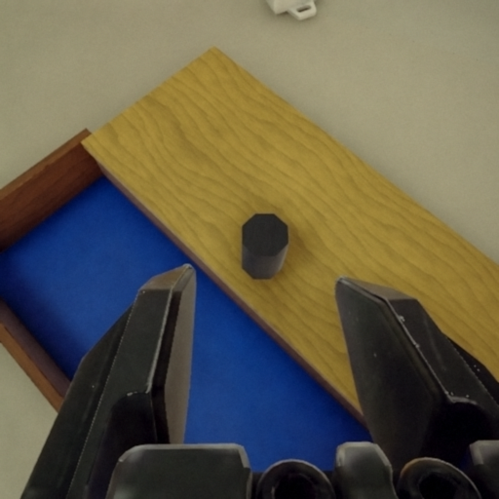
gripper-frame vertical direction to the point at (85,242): Down
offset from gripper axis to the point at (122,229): Left by 55mm / down by 14mm
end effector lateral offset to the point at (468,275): Right by 74mm
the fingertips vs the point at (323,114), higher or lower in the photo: Lower
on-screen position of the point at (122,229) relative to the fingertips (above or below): Above
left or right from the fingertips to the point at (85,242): Left
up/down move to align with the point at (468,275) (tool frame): Down by 15mm
